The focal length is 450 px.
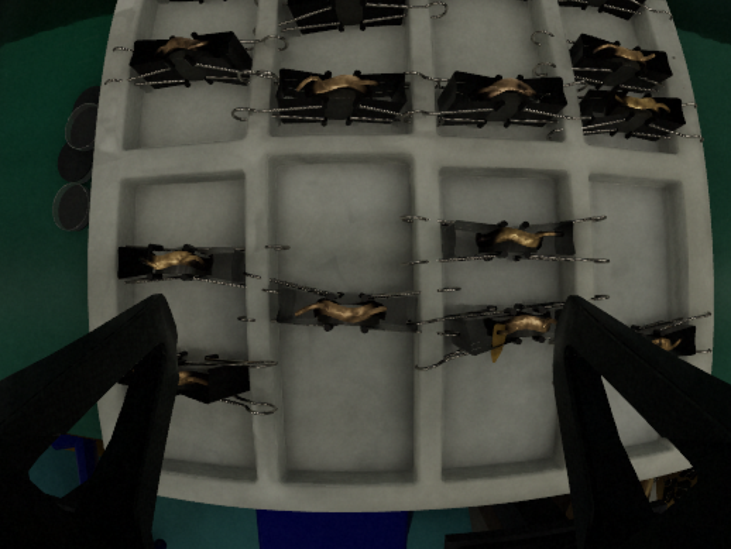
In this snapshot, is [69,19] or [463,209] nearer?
[463,209]

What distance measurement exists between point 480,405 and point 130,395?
9.61 inches

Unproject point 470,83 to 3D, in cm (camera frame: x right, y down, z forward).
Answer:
(6.7, -12.1, 26.1)

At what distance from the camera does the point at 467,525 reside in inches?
40.60

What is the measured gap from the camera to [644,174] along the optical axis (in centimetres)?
26.5

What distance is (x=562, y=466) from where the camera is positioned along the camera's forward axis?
265mm

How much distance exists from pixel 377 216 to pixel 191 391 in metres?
0.162

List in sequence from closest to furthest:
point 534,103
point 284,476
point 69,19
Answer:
point 534,103, point 284,476, point 69,19

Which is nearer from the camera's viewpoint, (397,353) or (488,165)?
(488,165)

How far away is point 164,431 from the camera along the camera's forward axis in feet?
0.307

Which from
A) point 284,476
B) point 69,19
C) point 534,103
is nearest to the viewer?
point 534,103

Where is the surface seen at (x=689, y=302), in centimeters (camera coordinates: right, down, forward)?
(23.3, 2.1, 26.3)

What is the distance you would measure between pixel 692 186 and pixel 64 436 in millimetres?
1404

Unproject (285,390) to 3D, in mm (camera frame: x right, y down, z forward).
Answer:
(-53, 77, 287)

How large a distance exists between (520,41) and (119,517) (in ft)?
1.171

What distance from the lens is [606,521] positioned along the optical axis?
76mm

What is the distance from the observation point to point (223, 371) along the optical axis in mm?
249

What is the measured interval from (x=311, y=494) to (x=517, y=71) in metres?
0.326

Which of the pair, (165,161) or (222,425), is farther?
(222,425)

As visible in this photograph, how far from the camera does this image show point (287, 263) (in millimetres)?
288

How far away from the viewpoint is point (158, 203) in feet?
0.945

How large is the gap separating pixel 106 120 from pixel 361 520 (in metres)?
0.710

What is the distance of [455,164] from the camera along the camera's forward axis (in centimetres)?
26.5
